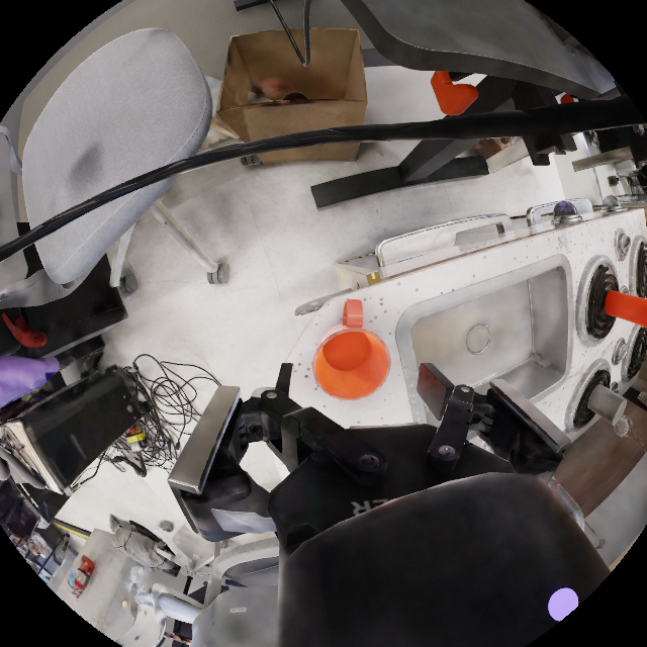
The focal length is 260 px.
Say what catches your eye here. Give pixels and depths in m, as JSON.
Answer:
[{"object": "grey cylinder", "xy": [602, 401], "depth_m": 0.218}, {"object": "red sauce bottle", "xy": [620, 305], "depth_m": 0.180}]

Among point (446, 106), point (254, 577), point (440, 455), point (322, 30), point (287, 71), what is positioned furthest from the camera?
point (254, 577)

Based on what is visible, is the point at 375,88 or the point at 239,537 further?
the point at 239,537

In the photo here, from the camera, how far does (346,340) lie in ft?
0.73

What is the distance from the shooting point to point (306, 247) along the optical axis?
0.74m

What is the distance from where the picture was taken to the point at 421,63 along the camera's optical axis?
0.06 meters

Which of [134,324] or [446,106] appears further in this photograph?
[134,324]

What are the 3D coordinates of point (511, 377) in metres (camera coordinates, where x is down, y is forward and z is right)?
(0.077, 0.303, 0.268)

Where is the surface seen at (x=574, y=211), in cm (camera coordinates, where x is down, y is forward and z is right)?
(-16.1, 22.8, 36.1)

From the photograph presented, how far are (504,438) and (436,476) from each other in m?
0.06

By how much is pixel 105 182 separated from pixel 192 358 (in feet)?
2.19

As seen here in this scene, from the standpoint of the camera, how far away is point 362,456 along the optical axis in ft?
0.23

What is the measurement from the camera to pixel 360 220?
0.73 metres

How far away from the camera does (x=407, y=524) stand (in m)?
0.03

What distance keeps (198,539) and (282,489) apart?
1.86 meters

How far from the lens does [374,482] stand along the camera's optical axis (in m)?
0.06

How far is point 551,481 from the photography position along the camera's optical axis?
0.556 ft

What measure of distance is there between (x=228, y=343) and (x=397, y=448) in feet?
2.62
